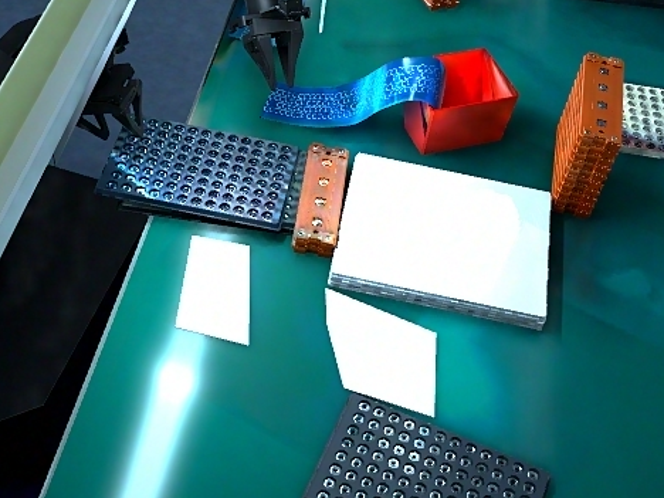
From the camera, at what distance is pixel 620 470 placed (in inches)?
52.15

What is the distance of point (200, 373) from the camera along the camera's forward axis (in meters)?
1.34

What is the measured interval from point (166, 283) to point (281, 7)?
1.284 feet

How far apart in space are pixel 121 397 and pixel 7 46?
1.436 ft

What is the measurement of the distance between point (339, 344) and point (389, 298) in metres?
0.11

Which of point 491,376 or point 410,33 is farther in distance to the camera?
point 410,33

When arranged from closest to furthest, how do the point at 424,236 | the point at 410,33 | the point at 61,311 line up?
the point at 424,236, the point at 410,33, the point at 61,311

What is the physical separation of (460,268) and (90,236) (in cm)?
93.2

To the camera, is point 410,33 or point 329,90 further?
point 410,33

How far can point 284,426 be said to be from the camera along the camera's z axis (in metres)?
1.30

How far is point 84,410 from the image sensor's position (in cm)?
128.3

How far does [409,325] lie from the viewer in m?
1.43

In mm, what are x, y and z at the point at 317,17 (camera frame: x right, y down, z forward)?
(-26, -398, 1853)

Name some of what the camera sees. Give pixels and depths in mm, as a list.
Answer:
- dark grey tray (297,185): 1547 mm
- blue patterned sheet (361,92): 1672 mm
- red plastic bin (467,87): 1711 mm
- white note paper (212,311): 1403 mm

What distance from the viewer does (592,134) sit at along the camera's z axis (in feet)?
4.92

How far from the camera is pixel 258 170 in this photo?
154.2 cm

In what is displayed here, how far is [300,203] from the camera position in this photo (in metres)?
1.51

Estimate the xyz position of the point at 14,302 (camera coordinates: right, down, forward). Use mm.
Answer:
(-593, 101, 2004)
